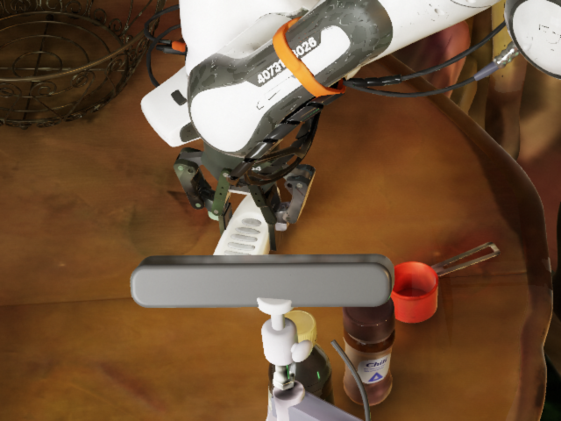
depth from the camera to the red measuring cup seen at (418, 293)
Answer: 225 cm
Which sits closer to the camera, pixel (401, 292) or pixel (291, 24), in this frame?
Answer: Pixel (291, 24)
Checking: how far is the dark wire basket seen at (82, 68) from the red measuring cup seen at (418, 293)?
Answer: 42 cm
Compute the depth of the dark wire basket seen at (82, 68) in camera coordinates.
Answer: 236 cm
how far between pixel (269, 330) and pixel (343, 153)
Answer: 89 cm
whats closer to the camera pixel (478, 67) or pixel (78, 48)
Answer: Pixel (78, 48)
